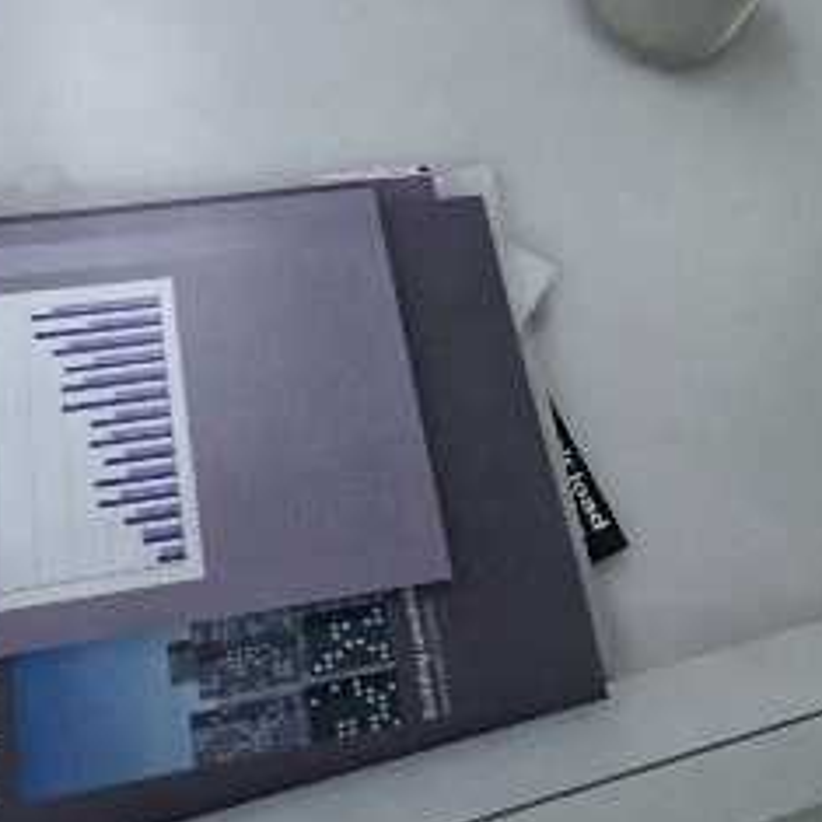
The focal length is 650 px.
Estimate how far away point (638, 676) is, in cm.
28.0
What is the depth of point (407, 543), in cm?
25.9
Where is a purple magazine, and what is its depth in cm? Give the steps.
Pixel: (120, 487)
Edge pixels: (73, 217), (206, 814)
Size in the image = √((206 - 73)² + (814 - 217)²) = 612 px
Real size ≈ 24.5 cm
Distance = focal length × real size / size in the image = 650 × 24.5 / 612 = 26.0 cm
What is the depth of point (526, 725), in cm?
24.8
